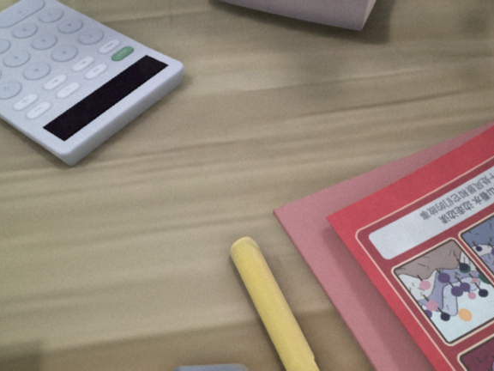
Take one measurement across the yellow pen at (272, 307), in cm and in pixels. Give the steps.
Physical span ~ 1.2 cm
Edges: (259, 314), (285, 301)
Span in pixels = sqrt((285 - 259)**2 + (314 - 301)**2) = 29 px
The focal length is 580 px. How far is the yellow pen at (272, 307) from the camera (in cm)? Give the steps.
Depth = focal length * physical span / span in pixels = 580 * 1.2 / 29 = 24.0 cm
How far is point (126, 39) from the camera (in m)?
0.347
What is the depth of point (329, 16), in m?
0.355
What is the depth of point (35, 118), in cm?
30.5
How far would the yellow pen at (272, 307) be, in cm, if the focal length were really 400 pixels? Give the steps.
Depth = focal length * physical span / span in pixels = 400 * 1.2 / 29 = 16.6 cm
